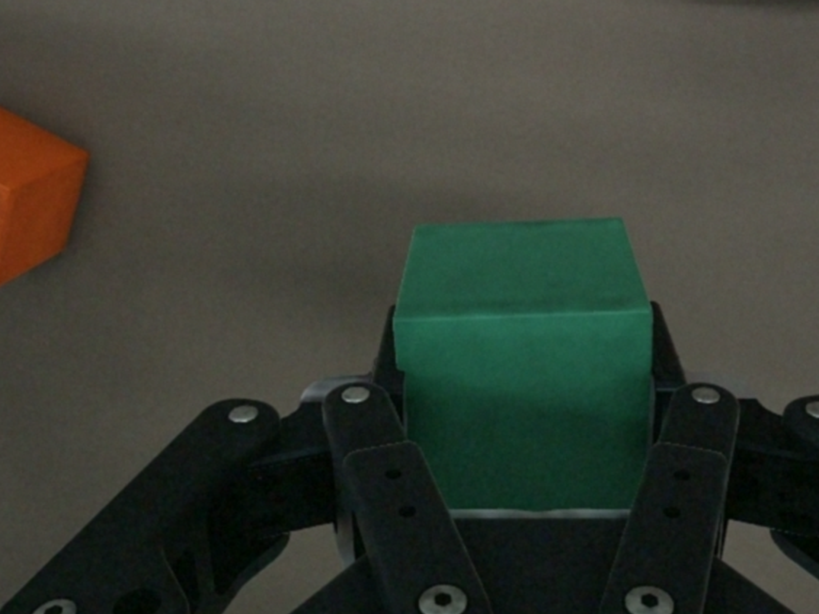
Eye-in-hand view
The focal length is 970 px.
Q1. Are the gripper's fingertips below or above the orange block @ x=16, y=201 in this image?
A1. In the image, the gripper's fingertips are below the orange block @ x=16, y=201.

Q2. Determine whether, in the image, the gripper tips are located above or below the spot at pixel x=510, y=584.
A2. The gripper tips appear above the spot at pixel x=510, y=584 in the image.

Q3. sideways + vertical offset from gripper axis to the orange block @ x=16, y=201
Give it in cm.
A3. You'd move 18.6 cm left and 2.1 cm down.

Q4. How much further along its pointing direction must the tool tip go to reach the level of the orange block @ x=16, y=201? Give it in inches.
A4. The orange block @ x=16, y=201: 5.8 in.

